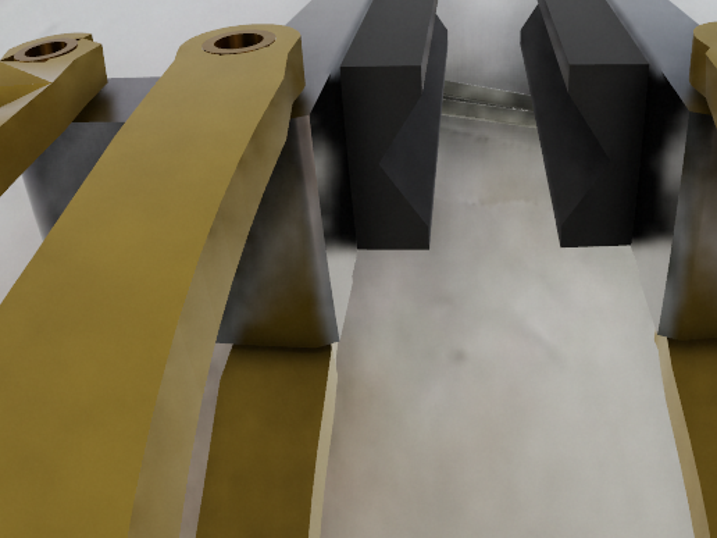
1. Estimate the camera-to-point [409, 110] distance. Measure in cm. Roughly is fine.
Roughly 7 cm.
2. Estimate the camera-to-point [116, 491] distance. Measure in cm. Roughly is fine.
Roughly 2 cm.
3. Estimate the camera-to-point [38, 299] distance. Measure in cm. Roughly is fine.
Roughly 3 cm.
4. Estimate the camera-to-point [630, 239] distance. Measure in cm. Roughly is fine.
Roughly 7 cm.
